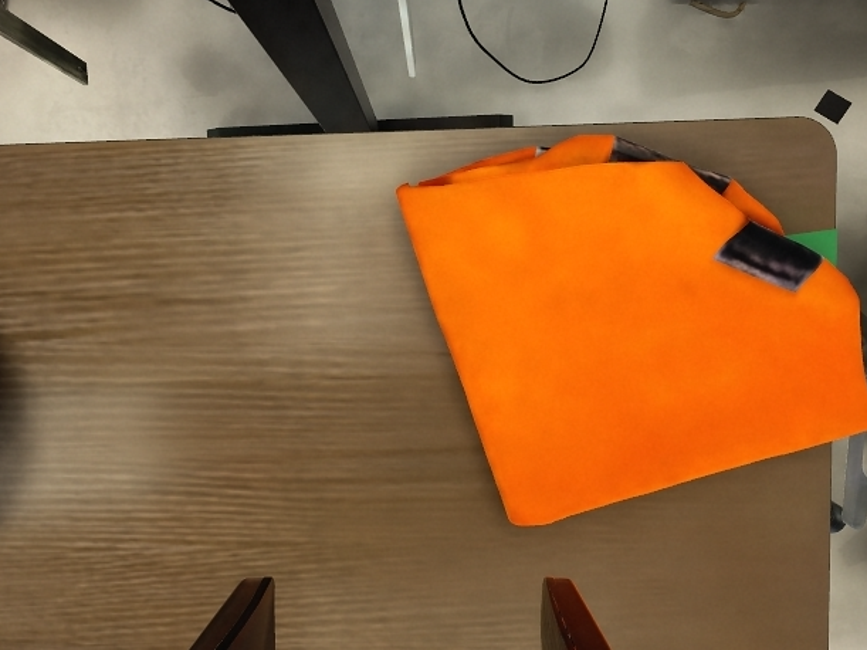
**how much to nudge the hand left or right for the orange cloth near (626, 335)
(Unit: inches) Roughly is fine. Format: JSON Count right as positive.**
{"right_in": 3}

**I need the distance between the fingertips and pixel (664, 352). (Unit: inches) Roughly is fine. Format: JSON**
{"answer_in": 5}

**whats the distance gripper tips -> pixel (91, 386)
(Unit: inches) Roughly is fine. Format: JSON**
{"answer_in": 7}

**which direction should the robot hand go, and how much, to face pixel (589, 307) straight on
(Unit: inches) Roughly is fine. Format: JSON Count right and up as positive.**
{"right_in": 3, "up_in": 3}

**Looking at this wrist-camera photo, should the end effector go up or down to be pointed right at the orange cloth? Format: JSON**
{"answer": "up"}

